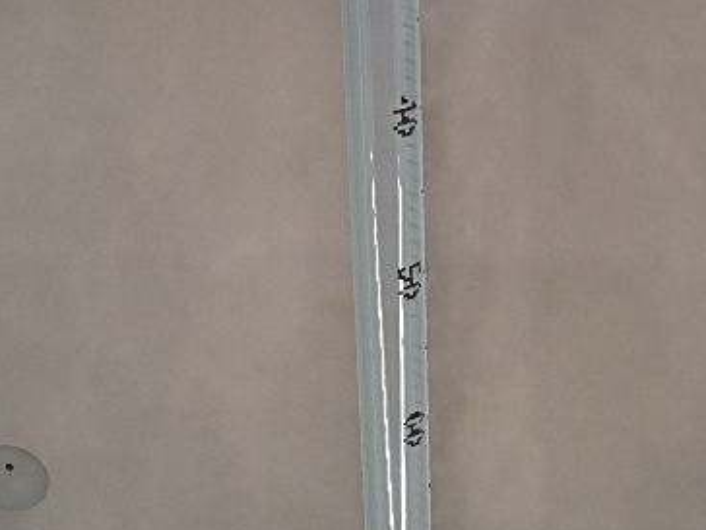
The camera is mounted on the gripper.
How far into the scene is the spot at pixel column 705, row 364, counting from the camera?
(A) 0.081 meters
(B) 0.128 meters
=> (B)
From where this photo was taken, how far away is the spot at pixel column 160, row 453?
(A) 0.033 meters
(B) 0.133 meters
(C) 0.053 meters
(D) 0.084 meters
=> (B)
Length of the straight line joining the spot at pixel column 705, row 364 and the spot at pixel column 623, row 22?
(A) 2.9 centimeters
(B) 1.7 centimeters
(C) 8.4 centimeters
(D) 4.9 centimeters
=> (A)
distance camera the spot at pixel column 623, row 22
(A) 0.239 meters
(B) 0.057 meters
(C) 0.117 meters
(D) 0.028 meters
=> (C)
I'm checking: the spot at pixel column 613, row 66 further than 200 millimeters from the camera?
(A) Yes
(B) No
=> (B)
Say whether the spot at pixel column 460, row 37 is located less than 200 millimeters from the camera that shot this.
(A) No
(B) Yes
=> (B)
